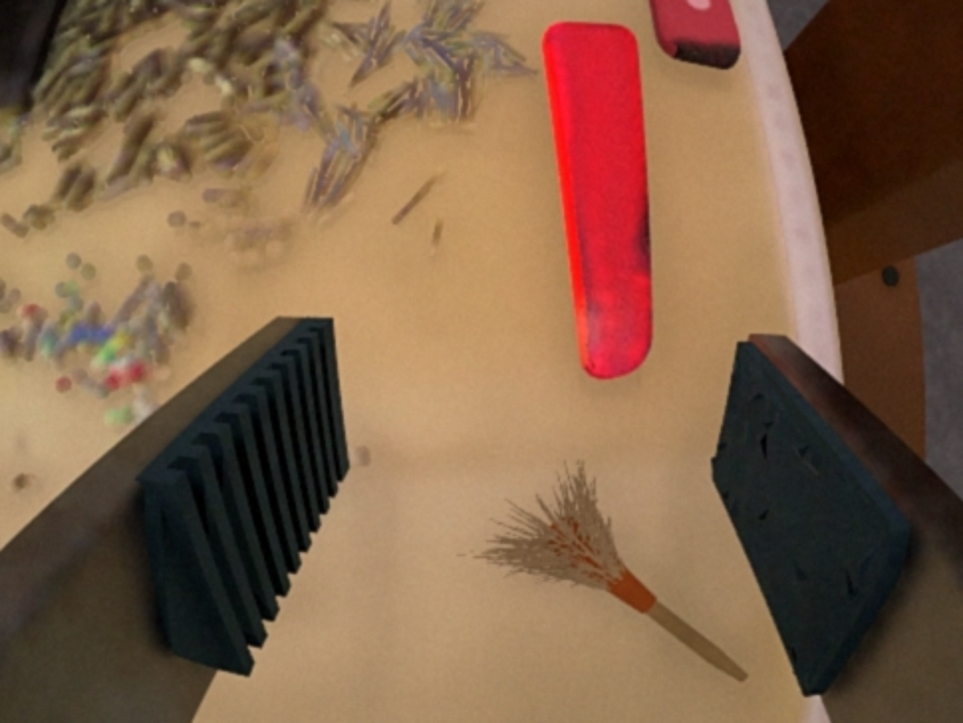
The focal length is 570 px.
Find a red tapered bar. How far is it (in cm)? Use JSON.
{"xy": [604, 130], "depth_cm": 11.3}
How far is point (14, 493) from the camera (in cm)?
10.1
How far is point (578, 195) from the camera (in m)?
0.11
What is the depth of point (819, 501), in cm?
4.7
